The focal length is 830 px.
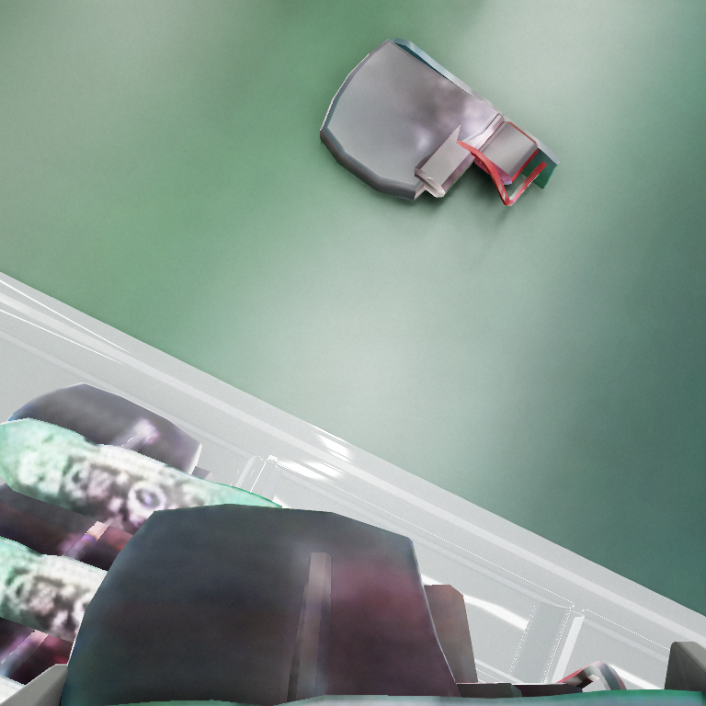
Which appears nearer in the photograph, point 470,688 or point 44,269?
point 470,688

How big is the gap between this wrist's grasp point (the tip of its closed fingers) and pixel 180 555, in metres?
0.034

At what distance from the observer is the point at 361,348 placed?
11.03 inches

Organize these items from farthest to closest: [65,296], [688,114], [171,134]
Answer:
[688,114], [171,134], [65,296]

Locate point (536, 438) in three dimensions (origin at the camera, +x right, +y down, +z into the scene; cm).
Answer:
(6.2, 2.9, 27.9)

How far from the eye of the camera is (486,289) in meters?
0.291

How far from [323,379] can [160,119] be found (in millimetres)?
111

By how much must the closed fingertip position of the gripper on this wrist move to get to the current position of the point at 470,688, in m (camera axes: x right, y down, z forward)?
(0.013, 0.000, 0.000)

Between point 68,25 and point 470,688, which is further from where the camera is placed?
point 68,25

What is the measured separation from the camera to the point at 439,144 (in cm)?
28.2

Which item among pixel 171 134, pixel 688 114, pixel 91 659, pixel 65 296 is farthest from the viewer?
pixel 688 114

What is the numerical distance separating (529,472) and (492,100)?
0.141 m

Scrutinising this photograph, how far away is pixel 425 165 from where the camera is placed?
0.279 meters

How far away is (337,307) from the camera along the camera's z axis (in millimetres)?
283

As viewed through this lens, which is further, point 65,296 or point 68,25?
point 68,25

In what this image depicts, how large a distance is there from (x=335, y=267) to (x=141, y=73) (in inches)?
3.99

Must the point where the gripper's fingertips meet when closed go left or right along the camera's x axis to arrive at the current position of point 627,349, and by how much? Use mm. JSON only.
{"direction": "right", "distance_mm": 94}

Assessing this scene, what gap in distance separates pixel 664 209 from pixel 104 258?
0.667 feet

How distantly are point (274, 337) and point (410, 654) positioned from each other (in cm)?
17.6

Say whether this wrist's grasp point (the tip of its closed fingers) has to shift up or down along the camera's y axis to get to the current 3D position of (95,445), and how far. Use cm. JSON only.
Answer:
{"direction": "up", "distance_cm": 2.1}

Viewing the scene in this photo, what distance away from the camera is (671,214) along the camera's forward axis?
1.010ft

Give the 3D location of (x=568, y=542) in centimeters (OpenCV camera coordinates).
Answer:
(7.0, 6.2, 27.0)

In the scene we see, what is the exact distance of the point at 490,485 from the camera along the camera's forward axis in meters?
0.272

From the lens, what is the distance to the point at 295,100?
0.995 ft

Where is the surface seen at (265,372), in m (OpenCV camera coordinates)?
(-0.029, 0.007, 0.274)

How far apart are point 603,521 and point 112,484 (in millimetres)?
158

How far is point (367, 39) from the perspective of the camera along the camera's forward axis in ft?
1.030
